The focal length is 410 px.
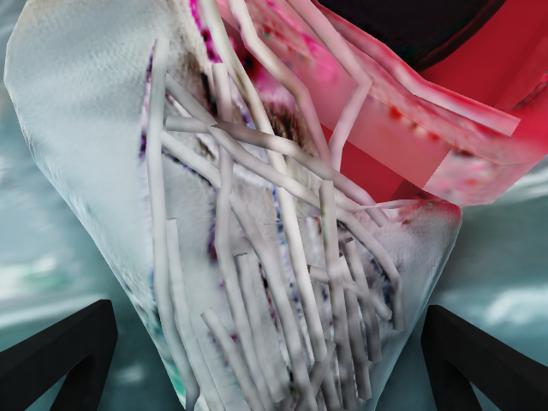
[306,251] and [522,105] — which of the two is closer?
[522,105]

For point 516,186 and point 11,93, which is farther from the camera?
point 516,186

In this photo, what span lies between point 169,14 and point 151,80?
1.6cm

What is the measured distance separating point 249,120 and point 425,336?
3.04 inches

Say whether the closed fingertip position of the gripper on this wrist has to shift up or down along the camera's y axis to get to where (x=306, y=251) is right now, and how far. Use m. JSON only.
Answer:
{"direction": "up", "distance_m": 0.021}

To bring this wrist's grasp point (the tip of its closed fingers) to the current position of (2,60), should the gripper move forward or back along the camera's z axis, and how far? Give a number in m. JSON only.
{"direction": "forward", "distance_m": 0.053}

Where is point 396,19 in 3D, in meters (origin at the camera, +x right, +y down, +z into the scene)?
(0.040, -0.061, 0.133)

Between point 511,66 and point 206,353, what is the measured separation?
160 mm

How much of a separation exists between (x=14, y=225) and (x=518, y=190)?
175mm

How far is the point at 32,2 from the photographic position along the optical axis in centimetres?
9.7

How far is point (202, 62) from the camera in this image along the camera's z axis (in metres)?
0.09

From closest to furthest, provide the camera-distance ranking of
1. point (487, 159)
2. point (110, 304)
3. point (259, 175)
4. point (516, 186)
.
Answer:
1. point (487, 159)
2. point (259, 175)
3. point (110, 304)
4. point (516, 186)

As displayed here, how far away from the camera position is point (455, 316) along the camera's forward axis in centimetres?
10.3

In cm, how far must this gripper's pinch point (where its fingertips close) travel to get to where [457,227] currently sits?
6.1

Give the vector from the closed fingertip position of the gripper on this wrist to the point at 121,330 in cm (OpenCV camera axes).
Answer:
(-4.5, 0.5, 0.7)

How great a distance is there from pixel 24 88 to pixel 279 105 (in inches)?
2.50

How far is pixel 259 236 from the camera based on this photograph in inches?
3.69

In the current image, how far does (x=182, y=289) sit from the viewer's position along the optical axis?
0.09 metres

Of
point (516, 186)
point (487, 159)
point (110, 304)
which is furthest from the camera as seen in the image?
point (516, 186)

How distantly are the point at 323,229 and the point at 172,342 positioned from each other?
44 millimetres

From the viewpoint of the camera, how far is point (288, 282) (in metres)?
0.10

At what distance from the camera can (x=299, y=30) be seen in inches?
3.22

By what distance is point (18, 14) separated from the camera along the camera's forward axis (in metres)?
0.18

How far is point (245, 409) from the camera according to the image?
0.306 ft

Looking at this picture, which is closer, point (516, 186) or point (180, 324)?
point (180, 324)

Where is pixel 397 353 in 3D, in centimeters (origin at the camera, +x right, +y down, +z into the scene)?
(3.5, 4.1, 11.4)

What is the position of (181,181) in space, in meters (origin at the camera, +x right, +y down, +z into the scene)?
(-0.021, -0.005, 0.095)
